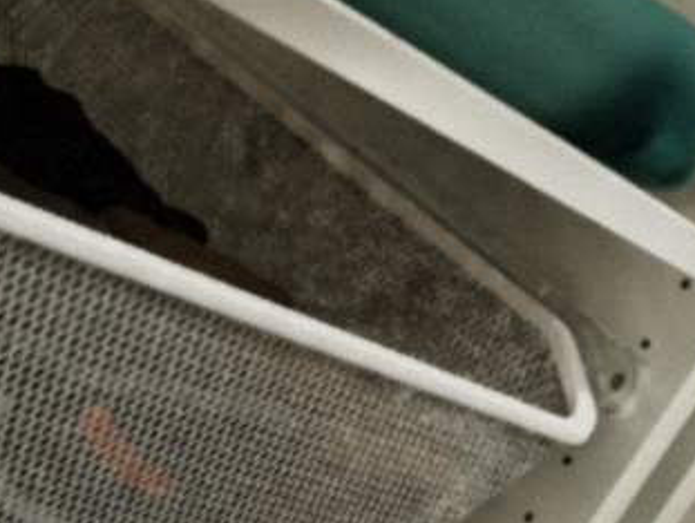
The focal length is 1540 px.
(1) Is point [229, 466] more distant from the camera than 1.4 m?
A) Yes B) No
Solution: B
(2) Find the depth of point [486, 179].
A) 1.20 m B) 0.78 m C) 0.51 m
Solution: B
(3) which of point [284, 421] and point [691, 434] does the camera see from farther away
A) point [691, 434] B) point [284, 421]
Solution: A
(4) Which is farther out, point [425, 244] or point [644, 63]?
A) point [644, 63] B) point [425, 244]
Solution: B
(5) How far away does point [425, 68] sit from the point where this was shot?
A) 0.50 m B) 0.32 m
Solution: A
